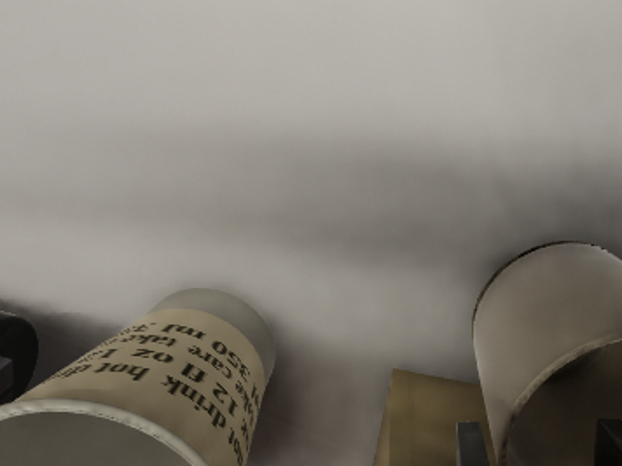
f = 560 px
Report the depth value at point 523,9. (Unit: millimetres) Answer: roughly 229 mm
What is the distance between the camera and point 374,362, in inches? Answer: roughly 11.1 in
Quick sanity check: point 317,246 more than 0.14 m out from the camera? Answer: yes
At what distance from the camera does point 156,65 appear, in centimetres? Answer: roughly 25.9 cm
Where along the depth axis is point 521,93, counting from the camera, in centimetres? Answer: roughly 23.7 cm
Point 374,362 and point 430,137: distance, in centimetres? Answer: roughly 11.4 cm
